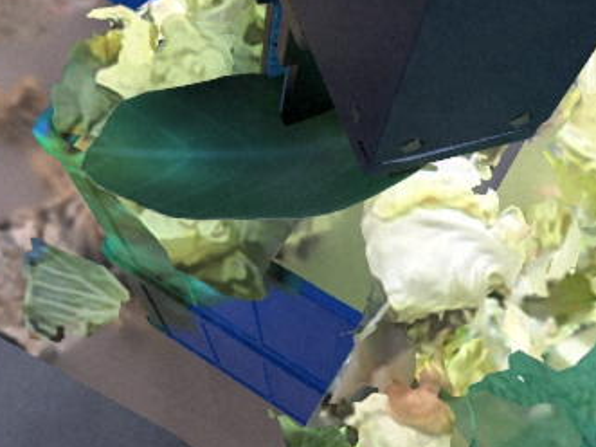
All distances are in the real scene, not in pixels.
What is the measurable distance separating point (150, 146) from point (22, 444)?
736 millimetres

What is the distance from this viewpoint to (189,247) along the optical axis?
0.75 m

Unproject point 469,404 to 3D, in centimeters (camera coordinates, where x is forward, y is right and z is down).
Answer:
(42.1, 8.6, 9.1)

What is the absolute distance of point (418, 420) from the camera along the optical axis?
43.6 centimetres

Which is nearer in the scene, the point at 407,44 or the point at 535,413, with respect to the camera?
the point at 407,44

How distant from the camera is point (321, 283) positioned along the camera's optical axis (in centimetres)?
79.4

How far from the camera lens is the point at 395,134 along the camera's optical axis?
0.16 m

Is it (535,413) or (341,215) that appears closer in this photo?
(535,413)

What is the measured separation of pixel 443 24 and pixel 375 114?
31 millimetres

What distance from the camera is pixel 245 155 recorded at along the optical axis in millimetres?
276

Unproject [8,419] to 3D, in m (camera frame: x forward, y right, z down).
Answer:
(0.931, -0.310, 0.209)

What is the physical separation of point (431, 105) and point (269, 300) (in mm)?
701

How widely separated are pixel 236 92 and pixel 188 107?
1.7cm

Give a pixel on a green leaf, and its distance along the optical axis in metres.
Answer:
[213, 166], 0.273 metres

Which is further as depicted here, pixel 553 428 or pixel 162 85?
pixel 162 85

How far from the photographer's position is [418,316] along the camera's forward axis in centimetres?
48.7

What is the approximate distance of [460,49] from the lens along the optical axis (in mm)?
142

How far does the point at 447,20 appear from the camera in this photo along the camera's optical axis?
0.13m
